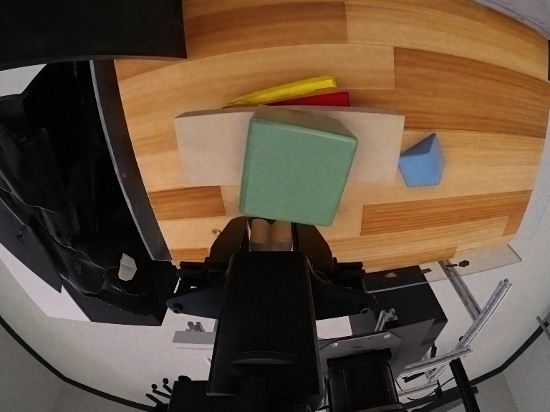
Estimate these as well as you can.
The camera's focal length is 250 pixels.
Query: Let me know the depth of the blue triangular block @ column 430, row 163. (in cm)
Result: 15.1
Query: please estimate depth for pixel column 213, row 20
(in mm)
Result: 125
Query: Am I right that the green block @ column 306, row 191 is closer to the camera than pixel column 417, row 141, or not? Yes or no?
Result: Yes
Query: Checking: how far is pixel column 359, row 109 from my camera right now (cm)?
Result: 9.1
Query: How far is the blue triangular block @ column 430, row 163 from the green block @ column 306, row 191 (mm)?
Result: 131
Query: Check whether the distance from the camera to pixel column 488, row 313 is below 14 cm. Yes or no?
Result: No
